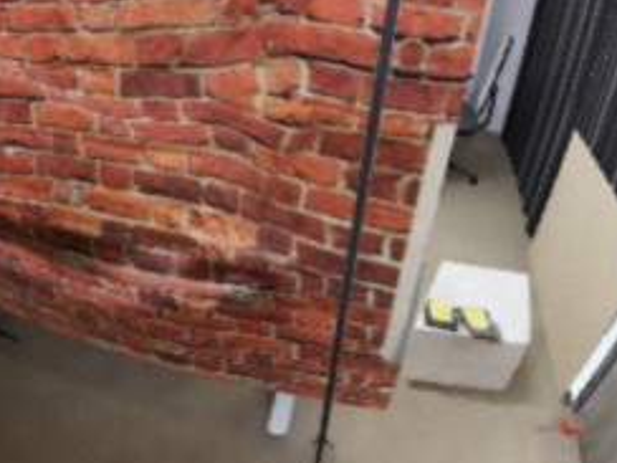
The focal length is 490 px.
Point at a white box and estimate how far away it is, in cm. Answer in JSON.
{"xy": [446, 332], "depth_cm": 177.9}
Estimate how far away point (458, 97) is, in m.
0.817
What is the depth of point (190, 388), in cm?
176.6
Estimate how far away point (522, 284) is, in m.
2.060
